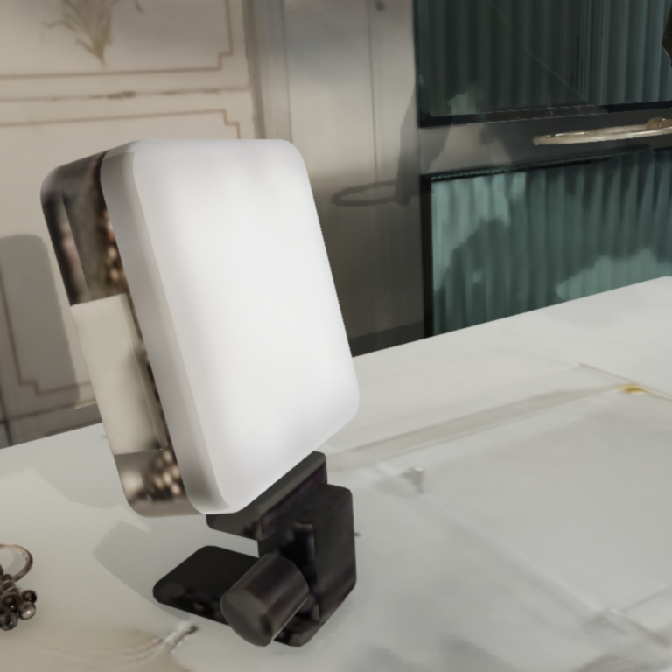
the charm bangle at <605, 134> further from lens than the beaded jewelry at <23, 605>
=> Yes.
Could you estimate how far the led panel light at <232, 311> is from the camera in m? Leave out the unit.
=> 0.154
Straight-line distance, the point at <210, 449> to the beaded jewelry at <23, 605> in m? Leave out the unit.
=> 0.080
